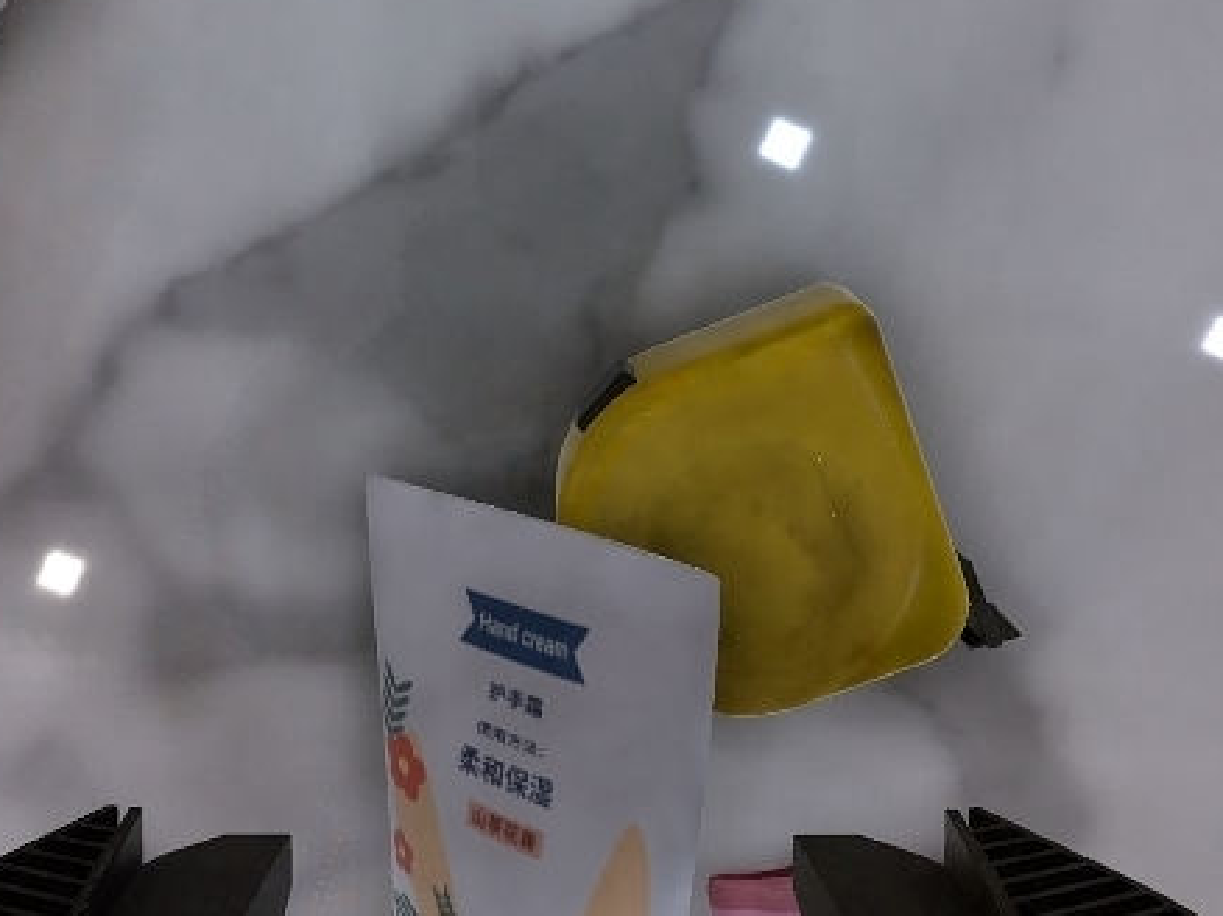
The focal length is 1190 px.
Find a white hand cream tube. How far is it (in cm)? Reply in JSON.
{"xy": [495, 836], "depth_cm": 15.7}
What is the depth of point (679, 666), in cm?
14.4
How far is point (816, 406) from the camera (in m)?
0.150
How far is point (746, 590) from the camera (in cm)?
15.6
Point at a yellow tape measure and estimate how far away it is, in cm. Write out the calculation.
Pixel: (679, 442)
Edge pixels: (678, 338), (840, 692)
Size in pixels = √((840 - 678)² + (692 - 338)²) = 389 px
True size ≈ 5.2 cm
Distance = focal length · true size / size in pixels = 1190 · 5.2 / 389 = 15.9 cm
